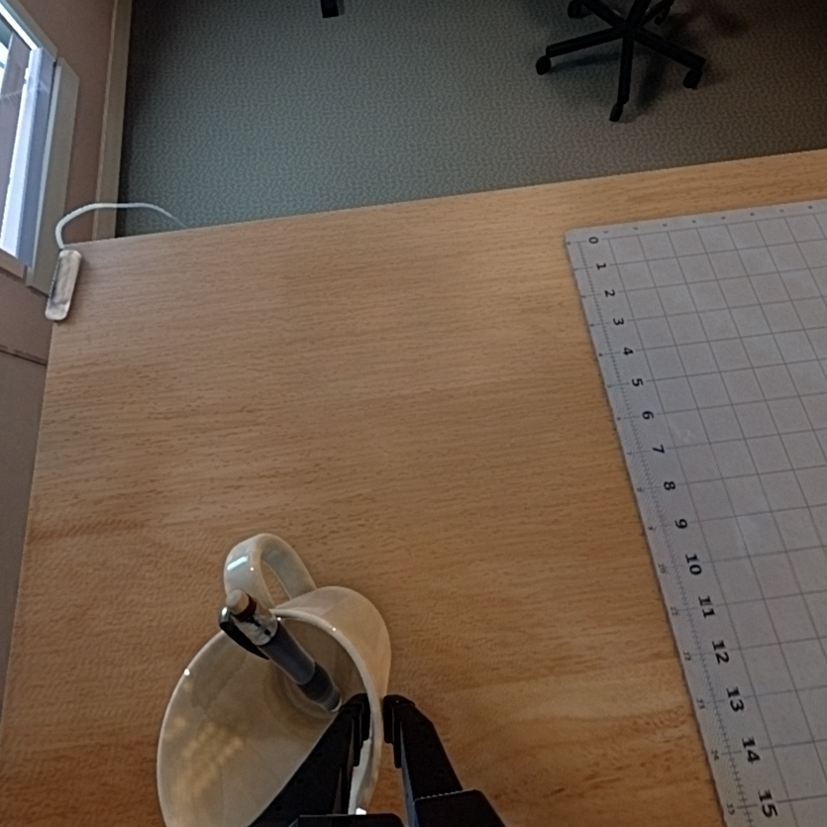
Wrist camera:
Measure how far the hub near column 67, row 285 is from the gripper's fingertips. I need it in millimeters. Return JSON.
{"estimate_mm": 388}
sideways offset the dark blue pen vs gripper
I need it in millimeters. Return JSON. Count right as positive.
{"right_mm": -42}
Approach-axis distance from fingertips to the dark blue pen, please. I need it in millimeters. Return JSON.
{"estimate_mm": 9}
